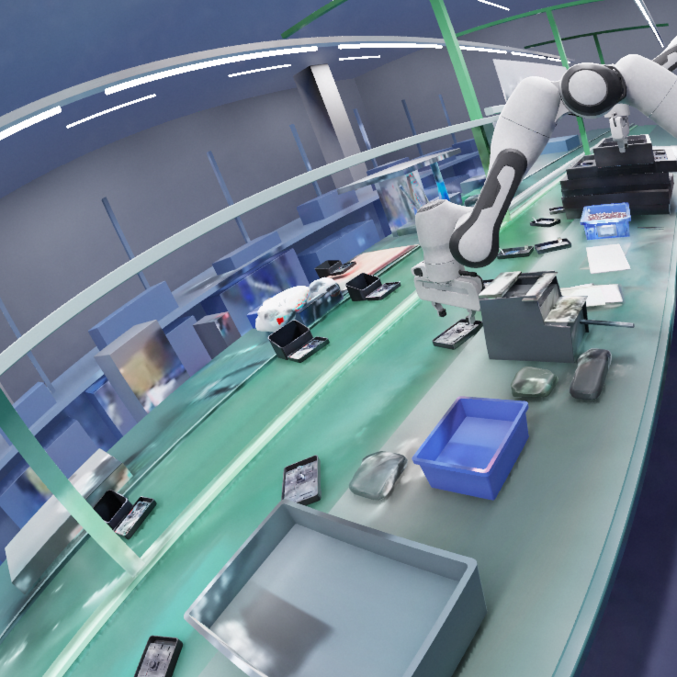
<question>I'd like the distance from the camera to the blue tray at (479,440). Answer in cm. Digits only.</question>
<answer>66.6</answer>
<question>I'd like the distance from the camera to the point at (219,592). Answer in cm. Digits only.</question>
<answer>52.9</answer>
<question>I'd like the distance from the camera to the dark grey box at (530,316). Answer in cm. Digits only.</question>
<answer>80.7</answer>
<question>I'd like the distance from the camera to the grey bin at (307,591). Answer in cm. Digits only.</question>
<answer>50.3</answer>
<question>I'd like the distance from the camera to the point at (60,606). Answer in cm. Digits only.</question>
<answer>80.5</answer>
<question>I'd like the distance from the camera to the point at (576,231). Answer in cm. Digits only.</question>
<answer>150.1</answer>
